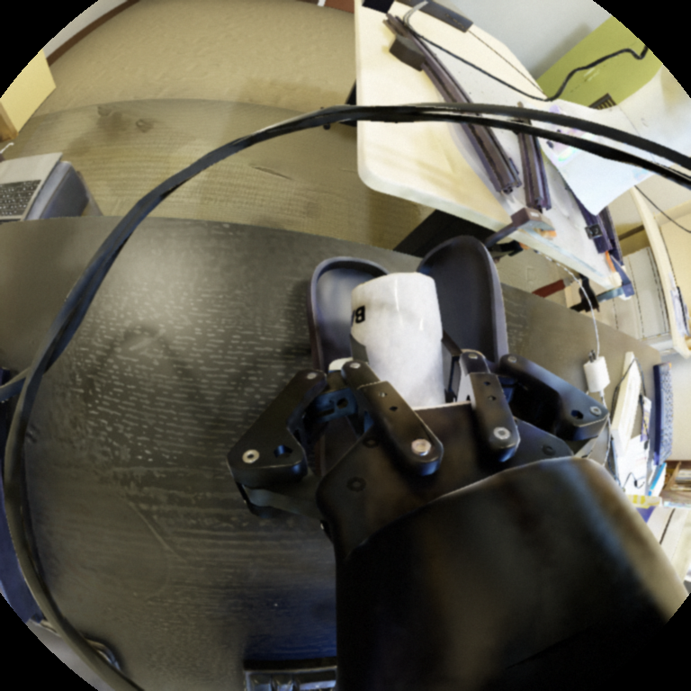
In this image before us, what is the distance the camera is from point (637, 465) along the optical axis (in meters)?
0.404

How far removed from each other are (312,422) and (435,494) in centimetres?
6.9

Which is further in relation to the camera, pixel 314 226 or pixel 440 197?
pixel 314 226

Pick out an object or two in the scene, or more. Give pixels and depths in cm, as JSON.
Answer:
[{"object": "keyboard", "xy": [665, 415], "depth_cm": 47.4}, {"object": "white box insert", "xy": [629, 407], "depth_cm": 37.5}, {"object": "white power adapter", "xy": [594, 372], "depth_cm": 31.6}]

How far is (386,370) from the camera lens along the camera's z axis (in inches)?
5.55

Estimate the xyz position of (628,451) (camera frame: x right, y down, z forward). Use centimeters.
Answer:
(60.3, 22.5, 38.5)

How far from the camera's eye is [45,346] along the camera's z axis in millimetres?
57

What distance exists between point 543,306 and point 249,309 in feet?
1.141

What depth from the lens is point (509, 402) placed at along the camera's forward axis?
126 mm

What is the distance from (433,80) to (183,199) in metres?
0.961

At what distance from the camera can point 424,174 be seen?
248 millimetres

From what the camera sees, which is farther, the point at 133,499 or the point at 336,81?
the point at 336,81

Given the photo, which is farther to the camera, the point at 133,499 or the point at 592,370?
the point at 592,370

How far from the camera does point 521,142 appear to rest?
0.321 meters

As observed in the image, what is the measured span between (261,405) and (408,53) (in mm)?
506

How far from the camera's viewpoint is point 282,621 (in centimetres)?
16.4

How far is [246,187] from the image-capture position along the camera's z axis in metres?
0.972

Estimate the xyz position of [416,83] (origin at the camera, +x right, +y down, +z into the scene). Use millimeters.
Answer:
(100, -370, 287)
